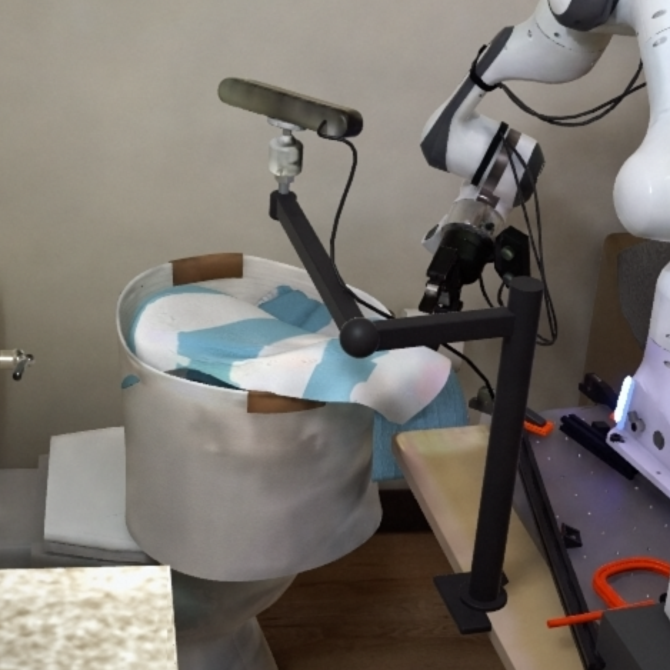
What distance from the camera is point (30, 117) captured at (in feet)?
8.84

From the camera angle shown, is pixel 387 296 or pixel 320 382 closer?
pixel 320 382

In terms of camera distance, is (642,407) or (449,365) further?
(449,365)

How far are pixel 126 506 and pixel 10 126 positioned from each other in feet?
2.37

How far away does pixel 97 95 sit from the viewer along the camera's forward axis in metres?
2.69

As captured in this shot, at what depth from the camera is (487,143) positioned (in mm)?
2277

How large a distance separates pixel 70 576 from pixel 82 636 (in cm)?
10.0

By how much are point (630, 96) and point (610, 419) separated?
0.95 metres

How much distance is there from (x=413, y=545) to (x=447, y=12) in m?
1.09

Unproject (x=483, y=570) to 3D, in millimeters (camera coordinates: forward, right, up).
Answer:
(1699, 160, -254)

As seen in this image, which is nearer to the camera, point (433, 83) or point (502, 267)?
point (502, 267)

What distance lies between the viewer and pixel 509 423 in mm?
1610

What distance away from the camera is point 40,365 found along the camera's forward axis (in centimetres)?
292.8

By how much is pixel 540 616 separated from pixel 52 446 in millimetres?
1135

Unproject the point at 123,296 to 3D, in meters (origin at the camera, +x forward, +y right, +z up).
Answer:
(2.325, -0.312, 0.057)

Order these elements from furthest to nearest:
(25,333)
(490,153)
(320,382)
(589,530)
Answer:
(25,333) > (490,153) > (320,382) > (589,530)

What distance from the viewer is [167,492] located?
227.2cm

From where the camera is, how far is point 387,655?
287.6cm

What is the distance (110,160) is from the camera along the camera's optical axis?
9.033 feet

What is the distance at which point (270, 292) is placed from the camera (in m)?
2.42

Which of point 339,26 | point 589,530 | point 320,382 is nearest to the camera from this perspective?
point 589,530

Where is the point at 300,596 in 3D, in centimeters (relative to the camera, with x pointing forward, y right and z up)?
(301.3, -6.6, -49.9)

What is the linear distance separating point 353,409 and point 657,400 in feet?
1.60
